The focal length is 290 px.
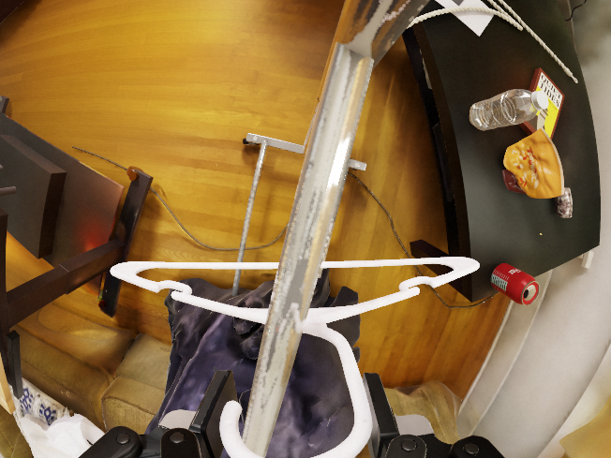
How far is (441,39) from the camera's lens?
46.0 cm

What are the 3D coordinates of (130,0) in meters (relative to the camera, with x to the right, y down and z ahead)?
(-0.765, -0.990, 0.793)

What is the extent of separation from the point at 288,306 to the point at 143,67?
46.10 inches

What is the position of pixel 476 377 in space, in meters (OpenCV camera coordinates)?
(0.852, 0.746, 1.116)

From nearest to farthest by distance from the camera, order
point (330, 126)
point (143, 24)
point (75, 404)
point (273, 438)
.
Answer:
point (330, 126)
point (273, 438)
point (75, 404)
point (143, 24)

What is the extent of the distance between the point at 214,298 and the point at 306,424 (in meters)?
0.58

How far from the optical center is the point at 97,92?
87.2 cm

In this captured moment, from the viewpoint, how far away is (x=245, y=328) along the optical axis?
2.285 feet

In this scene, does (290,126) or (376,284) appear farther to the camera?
(376,284)

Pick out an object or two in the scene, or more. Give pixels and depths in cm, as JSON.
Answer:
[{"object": "white rope", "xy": [422, 18], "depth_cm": 43.2}, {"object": "red soda can", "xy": [502, 277], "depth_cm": 51.2}, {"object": "metal clothes rack", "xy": [380, 13], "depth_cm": 6.4}, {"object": "white hanger", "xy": [234, 451], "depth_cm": 6.9}, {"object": "clear water bottle", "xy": [483, 115], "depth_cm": 44.0}, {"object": "orange snack bag", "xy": [529, 162], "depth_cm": 46.3}]

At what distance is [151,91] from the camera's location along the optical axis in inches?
34.73

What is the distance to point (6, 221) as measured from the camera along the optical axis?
13.09 inches

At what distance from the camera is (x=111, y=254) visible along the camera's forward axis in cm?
83.5

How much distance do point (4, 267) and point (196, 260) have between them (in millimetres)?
692

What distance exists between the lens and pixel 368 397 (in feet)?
0.31

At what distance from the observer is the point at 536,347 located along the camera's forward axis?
0.83 meters

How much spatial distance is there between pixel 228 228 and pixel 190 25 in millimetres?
798

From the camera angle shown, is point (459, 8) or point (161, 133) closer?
point (459, 8)
